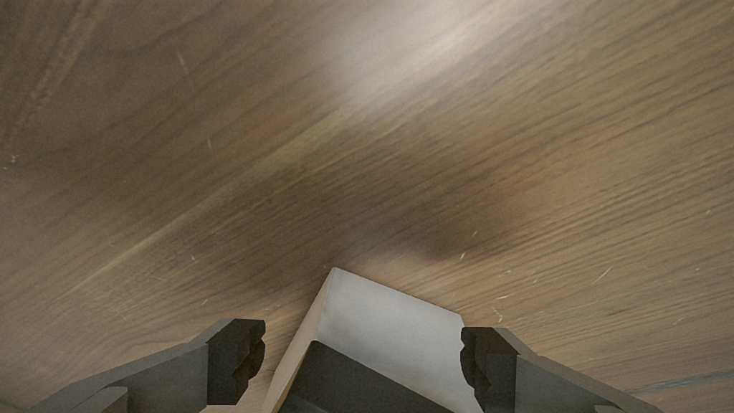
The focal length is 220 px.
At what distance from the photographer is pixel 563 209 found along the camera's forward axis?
0.418 feet

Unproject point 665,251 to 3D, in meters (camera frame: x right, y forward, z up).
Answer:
(0.187, 0.138, -0.028)

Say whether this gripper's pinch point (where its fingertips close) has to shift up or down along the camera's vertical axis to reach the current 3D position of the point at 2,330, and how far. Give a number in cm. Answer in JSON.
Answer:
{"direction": "down", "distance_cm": 6.7}

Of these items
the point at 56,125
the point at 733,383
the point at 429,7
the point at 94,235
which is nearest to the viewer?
the point at 429,7

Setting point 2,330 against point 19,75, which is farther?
point 2,330

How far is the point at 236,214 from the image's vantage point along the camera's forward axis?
13.8 centimetres

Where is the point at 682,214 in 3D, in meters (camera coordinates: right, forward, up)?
(0.180, 0.126, -0.004)

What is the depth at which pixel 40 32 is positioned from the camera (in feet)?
0.318

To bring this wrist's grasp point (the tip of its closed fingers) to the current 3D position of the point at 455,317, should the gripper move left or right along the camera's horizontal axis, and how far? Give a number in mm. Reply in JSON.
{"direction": "right", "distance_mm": 69}

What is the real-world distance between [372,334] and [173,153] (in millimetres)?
149

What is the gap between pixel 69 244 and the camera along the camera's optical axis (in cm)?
15.5

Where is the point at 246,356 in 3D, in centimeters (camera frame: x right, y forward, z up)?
(-3.9, 7.1, -4.9)

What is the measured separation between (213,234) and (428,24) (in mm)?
166

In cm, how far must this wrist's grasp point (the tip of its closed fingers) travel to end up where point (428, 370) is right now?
6.7

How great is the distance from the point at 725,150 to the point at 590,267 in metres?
0.083

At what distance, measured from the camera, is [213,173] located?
0.125 metres

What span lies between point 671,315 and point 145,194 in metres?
0.374

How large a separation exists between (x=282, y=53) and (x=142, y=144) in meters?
0.093

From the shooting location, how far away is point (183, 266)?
0.525 ft

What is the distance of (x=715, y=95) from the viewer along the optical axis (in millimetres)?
98

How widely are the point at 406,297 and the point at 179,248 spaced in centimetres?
16.3

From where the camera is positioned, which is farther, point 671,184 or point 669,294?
point 669,294

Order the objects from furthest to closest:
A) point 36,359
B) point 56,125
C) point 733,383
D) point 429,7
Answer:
1. point 36,359
2. point 733,383
3. point 56,125
4. point 429,7

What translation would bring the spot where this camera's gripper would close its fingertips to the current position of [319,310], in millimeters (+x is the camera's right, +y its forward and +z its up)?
(-27, 49, -12)

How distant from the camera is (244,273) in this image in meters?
0.161

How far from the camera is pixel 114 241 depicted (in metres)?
0.152

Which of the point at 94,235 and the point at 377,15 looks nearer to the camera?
the point at 377,15
